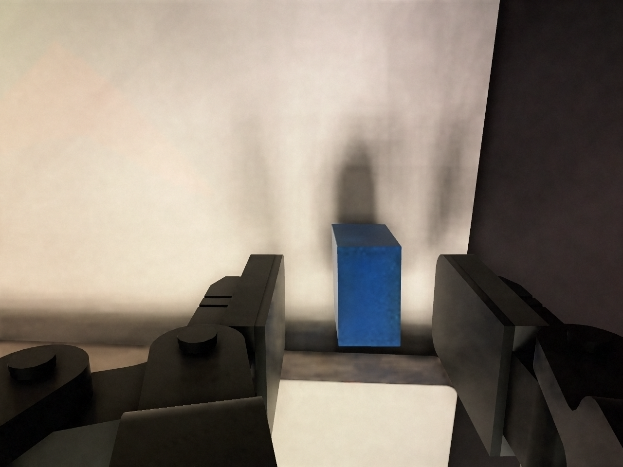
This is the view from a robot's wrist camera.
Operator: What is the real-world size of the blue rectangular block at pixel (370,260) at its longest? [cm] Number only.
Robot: 2.6
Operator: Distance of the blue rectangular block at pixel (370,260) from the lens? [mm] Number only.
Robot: 98
